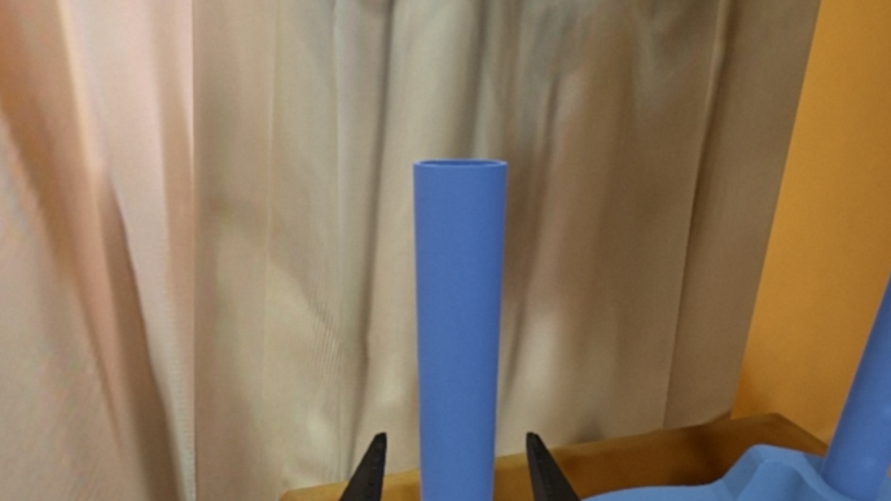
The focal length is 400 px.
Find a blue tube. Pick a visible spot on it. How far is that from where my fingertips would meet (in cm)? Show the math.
Where the fingertips would meet: pixel (456, 437), depth ≈ 12.1 cm
Blue tube: pixel (455, 452), depth ≈ 10.2 cm
Forward = object depth - fingertip depth = 10.2 - 12.1 = -1.9 cm
Right of the fingertips ≈ -0.1 cm
Down from the fingertips ≈ -0.4 cm
Straight-line distance = √(forward² + right² + down²) = √((-1.9)² + (-0.1)² + (-0.4)²) = 1.9 cm
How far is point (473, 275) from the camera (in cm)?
8.8
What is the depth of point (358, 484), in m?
0.099
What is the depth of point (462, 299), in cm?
8.9
